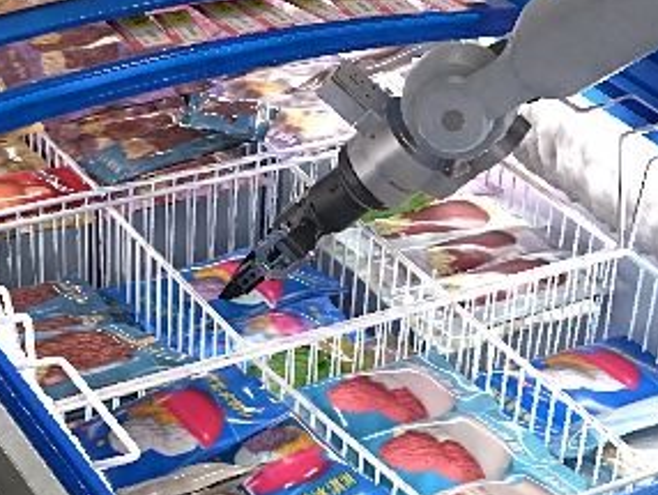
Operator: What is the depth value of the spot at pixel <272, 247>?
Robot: Approx. 1.55 meters.
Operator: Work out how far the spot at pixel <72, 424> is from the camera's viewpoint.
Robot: Approx. 1.39 meters.
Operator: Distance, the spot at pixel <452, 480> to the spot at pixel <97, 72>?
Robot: Approx. 0.44 meters.
